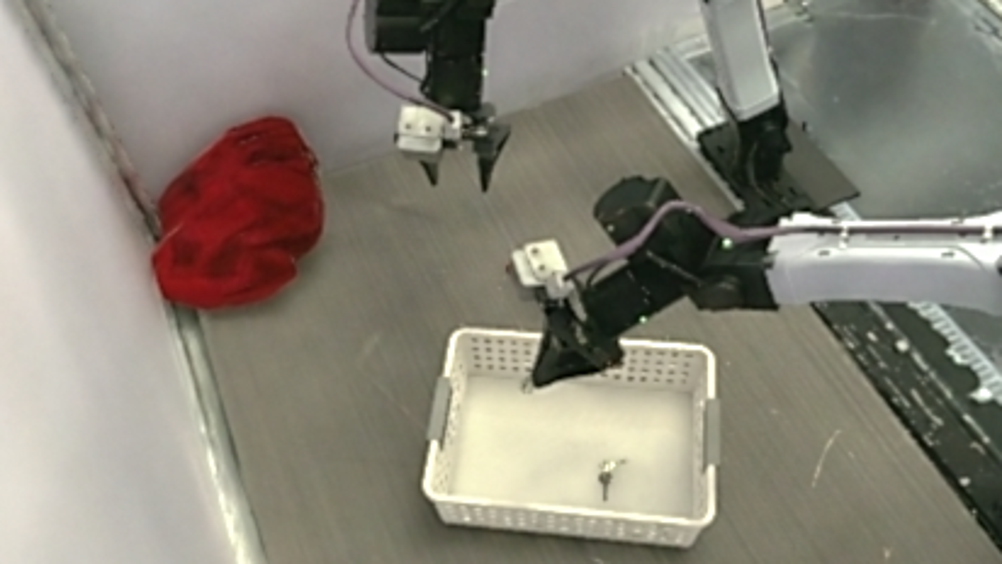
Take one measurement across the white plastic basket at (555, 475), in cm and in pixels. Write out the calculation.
Physical span: about 30.0 cm
Edges: (430, 419), (719, 448)
Span in pixels = sqrt((719 - 430)^2 + (448 - 419)^2) = 290 px
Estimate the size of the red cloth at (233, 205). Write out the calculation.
Physical span: about 22.8 cm
Edges: (223, 131), (248, 303)
Span in pixels = sqrt((248 - 223)^2 + (303 - 131)^2) = 174 px
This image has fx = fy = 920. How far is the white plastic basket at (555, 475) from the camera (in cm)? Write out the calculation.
Distance from the camera = focal length * physical span / span in pixels = 920 * 30.0 / 290 = 95.2 cm
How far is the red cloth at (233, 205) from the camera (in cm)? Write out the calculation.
Distance from the camera = focal length * physical span / span in pixels = 920 * 22.8 / 174 = 120.6 cm
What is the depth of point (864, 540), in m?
0.962
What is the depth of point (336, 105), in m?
1.237
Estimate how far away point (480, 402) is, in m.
1.085
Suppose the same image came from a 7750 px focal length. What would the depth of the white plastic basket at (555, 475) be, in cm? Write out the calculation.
Distance from the camera = focal length * physical span / span in pixels = 7750 * 30.0 / 290 = 801.7 cm
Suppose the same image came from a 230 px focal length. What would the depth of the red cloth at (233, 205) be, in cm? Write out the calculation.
Distance from the camera = focal length * physical span / span in pixels = 230 * 22.8 / 174 = 30.1 cm
